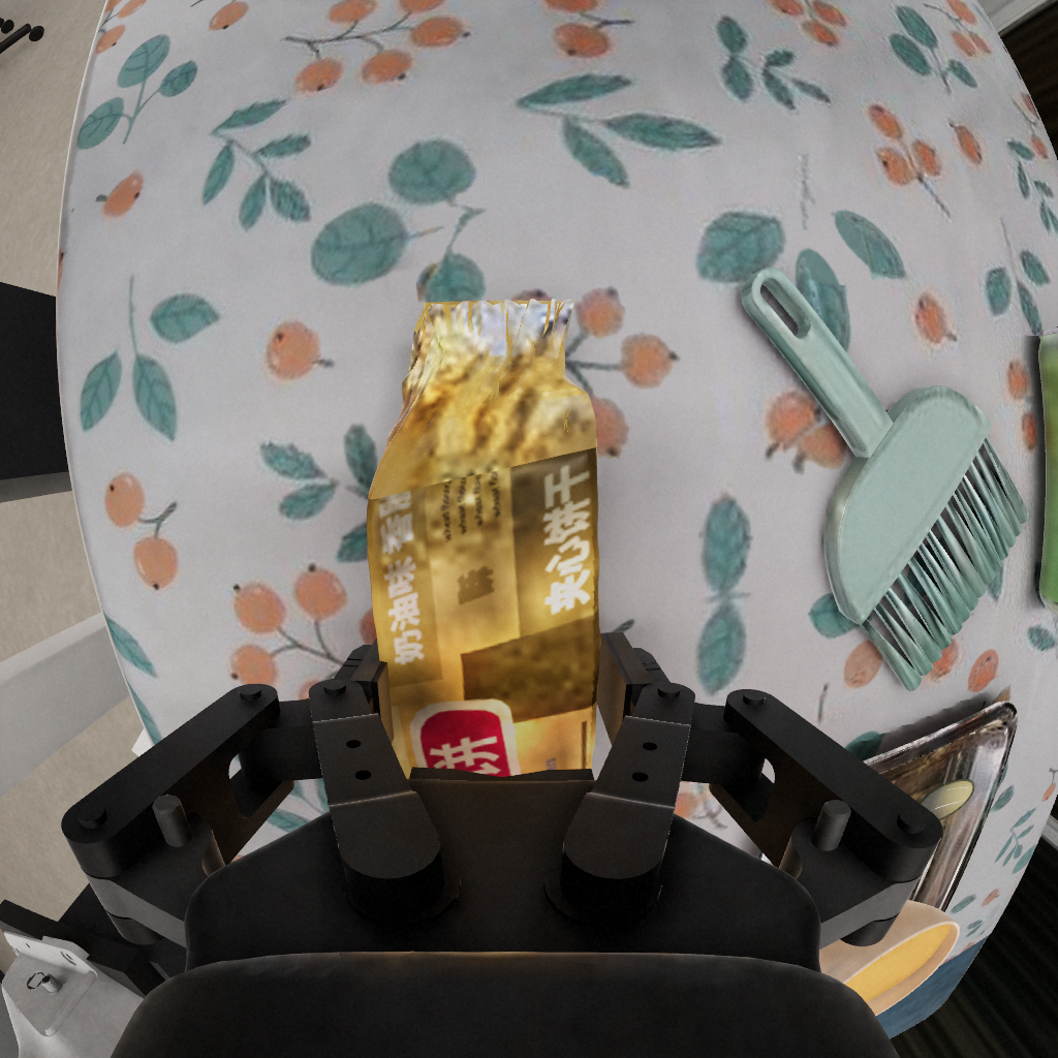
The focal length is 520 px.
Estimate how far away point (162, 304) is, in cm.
16.1
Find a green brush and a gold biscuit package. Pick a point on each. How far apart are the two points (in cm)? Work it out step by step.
Green brush: at (902, 458), depth ≈ 17.2 cm
Gold biscuit package: at (508, 627), depth ≈ 12.1 cm
Gap across the image ≈ 16.3 cm
Depth gap = 17.2 - 12.1 = 5.1 cm
Distance = √(gap across the image² + depth gap²) = √(16.3² + 5.1²) = 17.1 cm
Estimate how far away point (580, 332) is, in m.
0.172
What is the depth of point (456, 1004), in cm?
1.9
